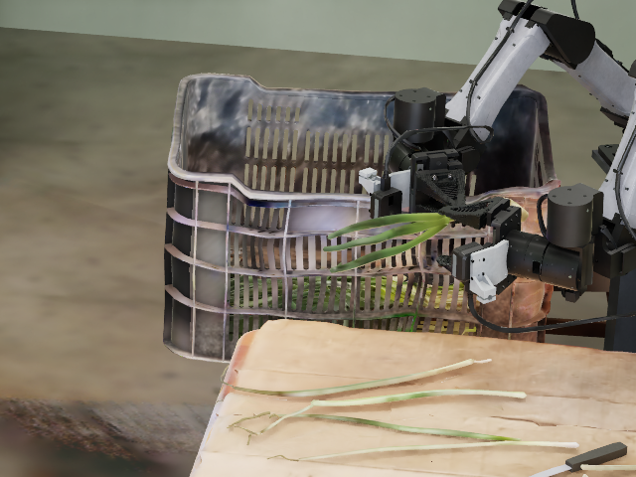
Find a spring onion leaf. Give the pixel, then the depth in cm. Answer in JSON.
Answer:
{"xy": [330, 403], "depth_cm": 299.2}

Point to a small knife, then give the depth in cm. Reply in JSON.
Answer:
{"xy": [606, 456], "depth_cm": 289.9}

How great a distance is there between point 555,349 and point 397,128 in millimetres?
371

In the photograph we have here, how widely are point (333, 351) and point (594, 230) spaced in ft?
1.410

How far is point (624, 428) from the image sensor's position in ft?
9.831

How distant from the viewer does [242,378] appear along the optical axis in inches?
121.47

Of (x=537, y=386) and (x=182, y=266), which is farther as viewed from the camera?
(x=182, y=266)

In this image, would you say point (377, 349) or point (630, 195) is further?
point (377, 349)

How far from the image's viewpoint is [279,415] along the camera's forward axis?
2972 mm

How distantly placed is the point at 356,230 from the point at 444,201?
15.0 centimetres

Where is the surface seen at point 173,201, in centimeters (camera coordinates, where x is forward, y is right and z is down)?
(351.6, -21.8, -5.6)

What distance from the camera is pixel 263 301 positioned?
3.541 m

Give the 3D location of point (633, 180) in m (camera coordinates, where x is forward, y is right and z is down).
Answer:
(2.957, 0.400, -0.074)

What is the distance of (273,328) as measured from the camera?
10.573 ft

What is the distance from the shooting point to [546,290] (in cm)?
355.5

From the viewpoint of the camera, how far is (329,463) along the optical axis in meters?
2.875

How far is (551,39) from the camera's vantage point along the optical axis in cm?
329.9

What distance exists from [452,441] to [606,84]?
748 millimetres

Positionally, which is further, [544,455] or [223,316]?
[223,316]
